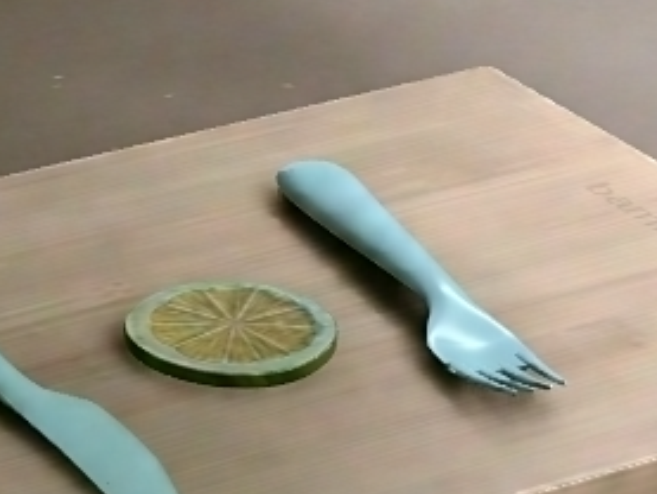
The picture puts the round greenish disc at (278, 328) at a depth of 1.28 metres.
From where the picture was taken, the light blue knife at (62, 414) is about 1.23 metres away.
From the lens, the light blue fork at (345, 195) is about 1.35 metres away.
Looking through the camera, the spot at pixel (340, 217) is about 1.34 metres away.
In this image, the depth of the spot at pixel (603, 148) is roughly 1.41 metres.
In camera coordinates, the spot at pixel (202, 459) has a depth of 1.22 metres.
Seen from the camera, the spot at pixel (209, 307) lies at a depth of 1.29 metres.
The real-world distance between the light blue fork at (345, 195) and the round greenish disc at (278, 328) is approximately 0.08 metres.
